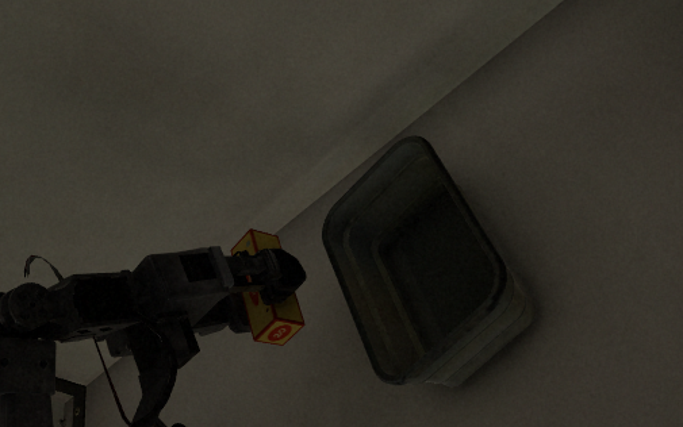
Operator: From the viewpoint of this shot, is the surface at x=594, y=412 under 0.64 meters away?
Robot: yep
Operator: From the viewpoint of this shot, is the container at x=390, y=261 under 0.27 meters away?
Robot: nope
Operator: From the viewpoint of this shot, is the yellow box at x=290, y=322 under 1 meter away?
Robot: yep
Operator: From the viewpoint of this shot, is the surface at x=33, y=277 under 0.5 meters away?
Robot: nope
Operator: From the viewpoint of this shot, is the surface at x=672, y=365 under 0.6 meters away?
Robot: yep
